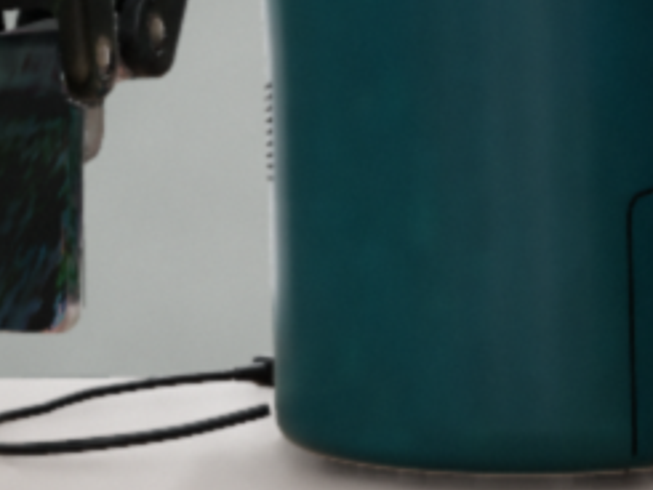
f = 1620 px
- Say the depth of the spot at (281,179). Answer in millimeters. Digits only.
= 758
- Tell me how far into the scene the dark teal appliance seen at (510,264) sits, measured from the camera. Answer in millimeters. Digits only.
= 686
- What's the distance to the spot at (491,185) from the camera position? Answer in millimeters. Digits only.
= 685
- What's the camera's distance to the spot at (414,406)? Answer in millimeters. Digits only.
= 700
